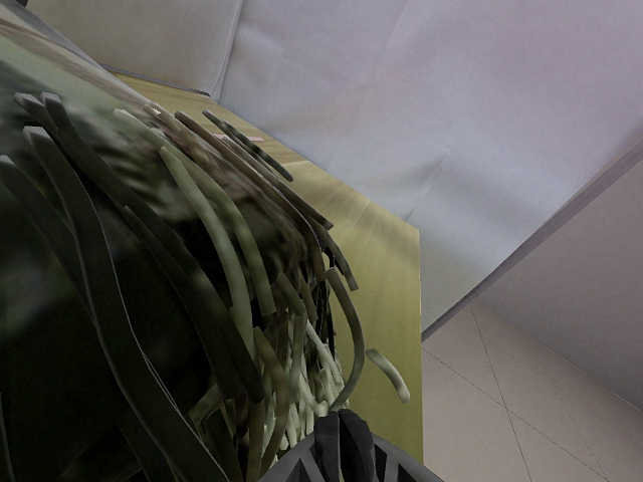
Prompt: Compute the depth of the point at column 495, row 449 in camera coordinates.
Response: I'd estimate 107.0 cm.

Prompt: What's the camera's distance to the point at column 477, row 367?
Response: Roughly 149.8 cm.

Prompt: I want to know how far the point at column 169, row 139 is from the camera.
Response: I'd estimate 6.8 cm.

